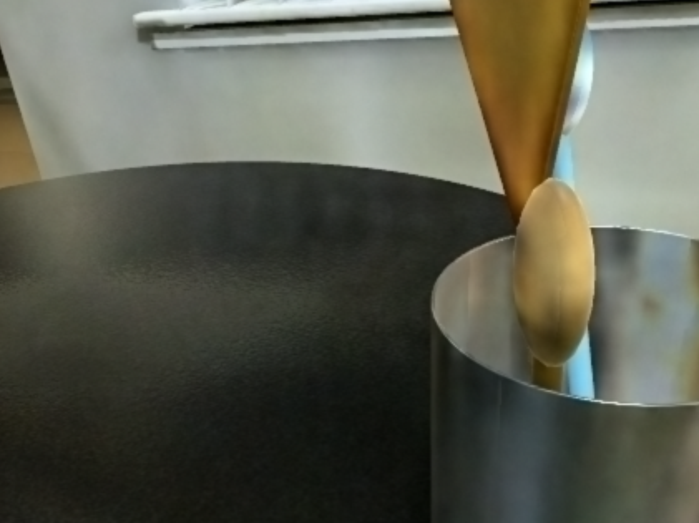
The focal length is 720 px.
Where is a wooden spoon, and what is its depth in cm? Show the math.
Pixel: (563, 312)
Opposite edges: (513, 284), (594, 284)
Size in pixels = 594 - 513 = 81 px
Real size ≈ 2.2 cm
Distance from the camera = focal length * real size / size in pixels = 720 * 2.2 / 81 = 19.6 cm
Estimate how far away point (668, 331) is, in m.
0.30
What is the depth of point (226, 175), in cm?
86.2
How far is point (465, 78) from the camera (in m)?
0.99
